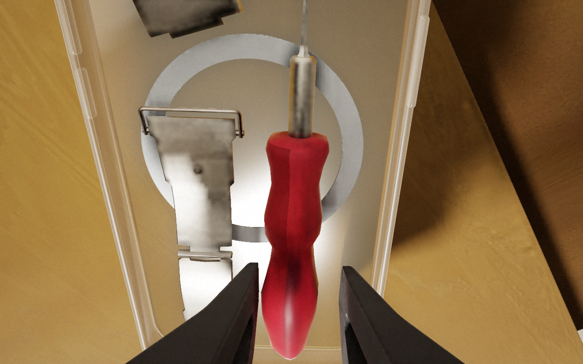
How far does the camera sit from pixel <218, 353>? I need it in cm.
Approximately 6.3 centimeters.
How much further away from here is pixel <579, 226> than the silver folding watch clasp located at <204, 156>? I need it in cm.
Approximately 4.7 centimeters.
Length of the straight line joining pixel <218, 353> and the silver folding watch clasp located at <204, 156>? I need it in cm.
Approximately 4.9 centimeters.
Given 4.2 centimeters, is the red screwdriver located at <284, 322> nearer the camera than that? Yes or no?
No.
Estimate how far from the lens pixel <446, 116> is. I need it in cm.
Approximately 9.5 centimeters.
